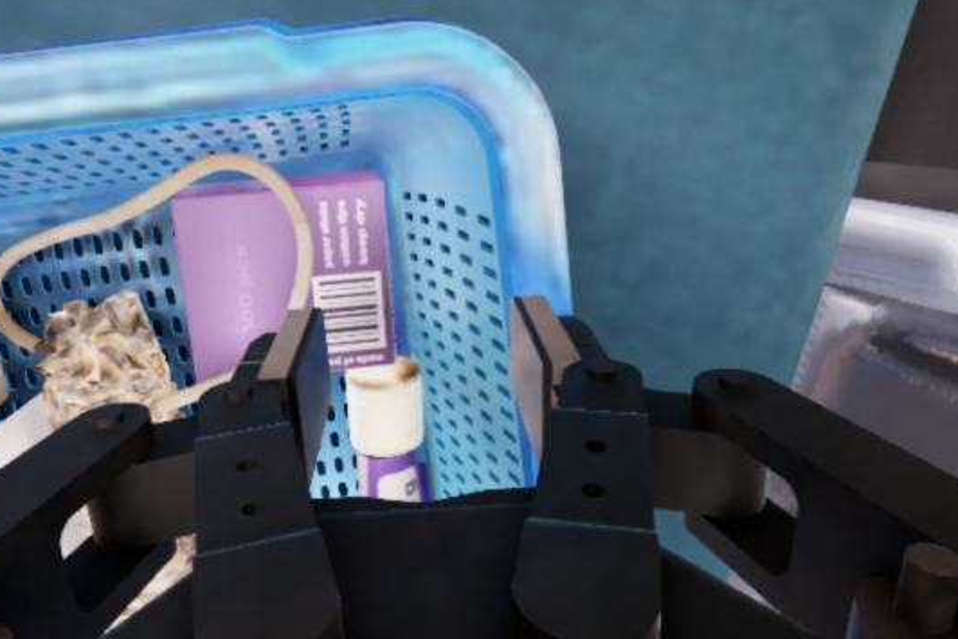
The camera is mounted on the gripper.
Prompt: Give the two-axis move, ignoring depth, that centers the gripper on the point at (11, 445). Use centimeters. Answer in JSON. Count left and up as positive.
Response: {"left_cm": 14.4, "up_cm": -7.6}

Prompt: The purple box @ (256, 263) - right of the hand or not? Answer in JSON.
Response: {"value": false}

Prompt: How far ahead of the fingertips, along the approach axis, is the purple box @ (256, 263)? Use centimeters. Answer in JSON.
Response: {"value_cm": 9.4}

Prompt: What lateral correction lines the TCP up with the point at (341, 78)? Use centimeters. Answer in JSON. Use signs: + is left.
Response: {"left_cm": 1.9}

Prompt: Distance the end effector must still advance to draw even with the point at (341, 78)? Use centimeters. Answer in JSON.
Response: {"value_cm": 5.0}

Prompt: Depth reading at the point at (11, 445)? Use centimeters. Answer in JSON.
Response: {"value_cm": 27.0}

